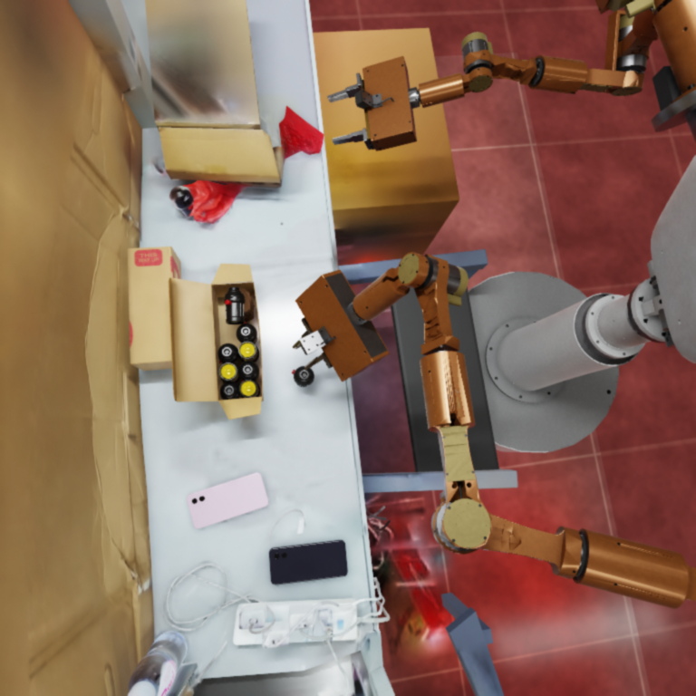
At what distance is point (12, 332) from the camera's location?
64.5 centimetres

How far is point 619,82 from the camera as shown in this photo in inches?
41.92

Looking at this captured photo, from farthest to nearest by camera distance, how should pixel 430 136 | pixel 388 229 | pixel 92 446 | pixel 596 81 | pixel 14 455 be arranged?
1. pixel 388 229
2. pixel 430 136
3. pixel 596 81
4. pixel 92 446
5. pixel 14 455

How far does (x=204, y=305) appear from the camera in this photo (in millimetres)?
980

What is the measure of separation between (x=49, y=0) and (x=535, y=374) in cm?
124.0

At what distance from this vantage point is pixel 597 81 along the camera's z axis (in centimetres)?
105.7

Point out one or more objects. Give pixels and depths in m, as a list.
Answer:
- red plastic bag (304, 137): 1.133 m
- dark phone (320, 554): 1.008 m
- smartphone (215, 497): 1.008 m
- large brown cardboard carton (184, 91): 0.994 m
- clear water bottle (168, 661): 0.823 m

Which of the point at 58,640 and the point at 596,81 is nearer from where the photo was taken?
the point at 58,640

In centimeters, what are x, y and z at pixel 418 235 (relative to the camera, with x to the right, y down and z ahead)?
(21.7, -34.9, 165.8)

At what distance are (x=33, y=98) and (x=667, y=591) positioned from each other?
100.3cm

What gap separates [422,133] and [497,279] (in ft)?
1.556

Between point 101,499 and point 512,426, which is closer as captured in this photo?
point 101,499

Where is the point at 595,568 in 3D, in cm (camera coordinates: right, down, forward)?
(29.5, 26.3, 63.9)

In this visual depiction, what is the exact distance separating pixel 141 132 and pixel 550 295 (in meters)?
1.189

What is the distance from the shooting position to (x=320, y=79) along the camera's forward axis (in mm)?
1465

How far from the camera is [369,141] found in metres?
1.056

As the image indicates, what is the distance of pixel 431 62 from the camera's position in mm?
1510

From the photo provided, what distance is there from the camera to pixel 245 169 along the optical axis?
40.84 inches
